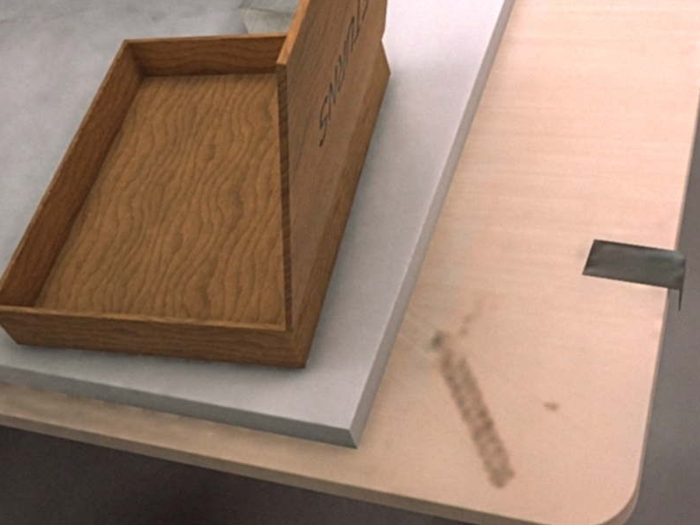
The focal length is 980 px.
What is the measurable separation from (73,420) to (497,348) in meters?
0.21

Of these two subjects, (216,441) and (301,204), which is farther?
(216,441)

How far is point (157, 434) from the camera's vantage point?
475 millimetres

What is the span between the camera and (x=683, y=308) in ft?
3.79

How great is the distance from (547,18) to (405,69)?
0.10 meters

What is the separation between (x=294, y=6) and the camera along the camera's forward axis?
1.907 ft

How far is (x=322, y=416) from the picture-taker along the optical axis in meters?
0.44

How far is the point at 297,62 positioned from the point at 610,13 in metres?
0.33

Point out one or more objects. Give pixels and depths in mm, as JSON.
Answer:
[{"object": "box", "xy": [241, 227], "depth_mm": 510}]

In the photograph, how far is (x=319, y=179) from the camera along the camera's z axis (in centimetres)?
41.2

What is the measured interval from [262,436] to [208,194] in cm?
14.2

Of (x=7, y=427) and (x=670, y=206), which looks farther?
(x=7, y=427)

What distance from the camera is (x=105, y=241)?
0.53 m

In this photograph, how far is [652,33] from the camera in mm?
560

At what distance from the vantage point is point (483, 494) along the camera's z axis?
41.7 centimetres

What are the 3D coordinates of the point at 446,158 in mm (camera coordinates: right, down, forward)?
(51, -54, 516)

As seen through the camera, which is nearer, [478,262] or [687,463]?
[478,262]

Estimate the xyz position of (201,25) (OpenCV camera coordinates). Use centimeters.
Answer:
(-9.6, -15.4, 63.7)
